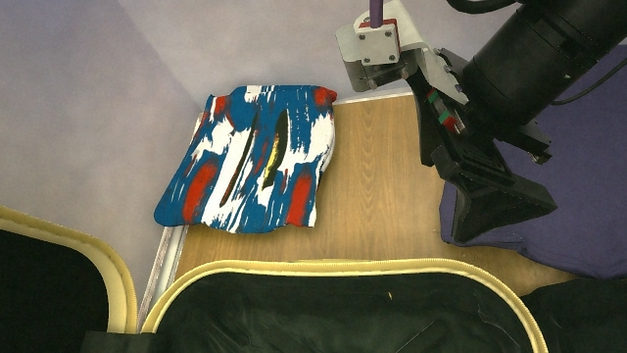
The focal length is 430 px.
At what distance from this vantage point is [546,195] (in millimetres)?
292

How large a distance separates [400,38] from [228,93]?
0.612m

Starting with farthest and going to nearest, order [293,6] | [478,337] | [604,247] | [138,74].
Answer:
[138,74]
[293,6]
[604,247]
[478,337]

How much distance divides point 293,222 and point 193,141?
26.5 cm

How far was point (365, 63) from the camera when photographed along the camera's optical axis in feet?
0.780

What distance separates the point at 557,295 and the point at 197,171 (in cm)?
52.2

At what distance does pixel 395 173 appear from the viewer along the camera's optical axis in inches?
24.78

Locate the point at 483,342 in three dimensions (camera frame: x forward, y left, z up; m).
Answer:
(0.443, -0.173, -0.169)

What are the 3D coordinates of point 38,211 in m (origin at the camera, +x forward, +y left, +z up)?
(0.518, 0.328, -0.041)

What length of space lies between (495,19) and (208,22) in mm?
435

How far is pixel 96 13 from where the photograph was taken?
61.9cm

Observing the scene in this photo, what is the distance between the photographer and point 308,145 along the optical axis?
66.5 centimetres

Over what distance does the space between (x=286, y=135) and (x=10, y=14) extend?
382mm

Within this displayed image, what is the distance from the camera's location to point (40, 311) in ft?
1.335

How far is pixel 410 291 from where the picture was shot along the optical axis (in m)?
0.444

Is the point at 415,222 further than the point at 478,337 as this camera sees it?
Yes

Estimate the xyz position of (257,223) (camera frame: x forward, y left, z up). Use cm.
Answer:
(62.2, 8.1, -6.7)

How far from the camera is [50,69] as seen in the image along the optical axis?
0.545 m

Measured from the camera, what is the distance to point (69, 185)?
1.834 feet

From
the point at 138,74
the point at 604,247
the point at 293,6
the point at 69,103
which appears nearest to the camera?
the point at 604,247

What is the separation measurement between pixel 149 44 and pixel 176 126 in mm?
145

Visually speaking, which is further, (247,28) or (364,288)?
(247,28)
